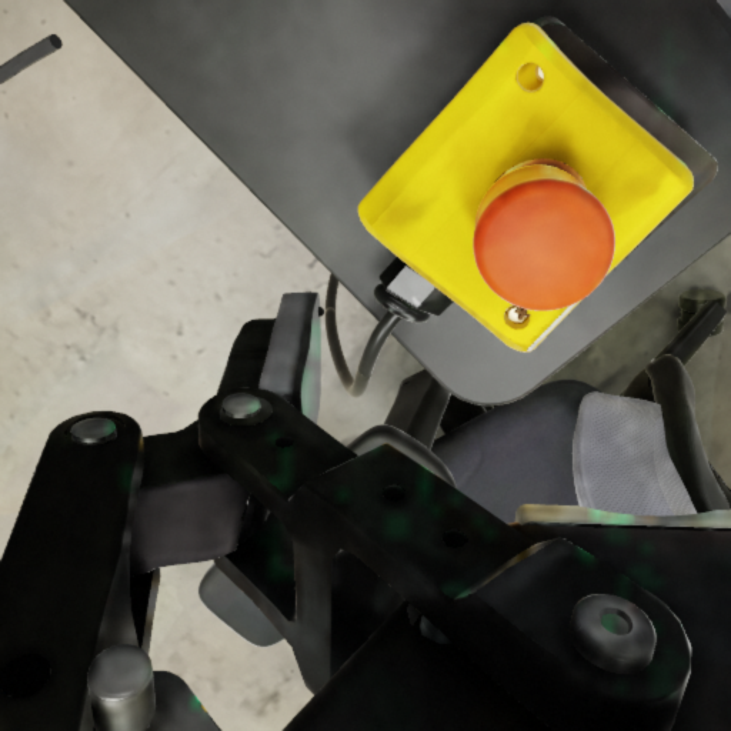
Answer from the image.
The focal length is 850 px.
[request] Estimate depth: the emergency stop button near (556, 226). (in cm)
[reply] Roughly 22.1 centimeters from the viewpoint.
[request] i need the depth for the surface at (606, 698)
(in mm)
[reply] Around 67 millimeters.
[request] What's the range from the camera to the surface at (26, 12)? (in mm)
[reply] About 1082 millimeters.
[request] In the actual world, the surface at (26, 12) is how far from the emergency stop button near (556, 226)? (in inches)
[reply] Straight line: 42.0 inches.
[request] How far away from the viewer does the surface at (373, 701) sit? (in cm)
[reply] Estimated at 7.6 centimeters.
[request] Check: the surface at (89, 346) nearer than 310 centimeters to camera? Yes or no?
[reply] yes
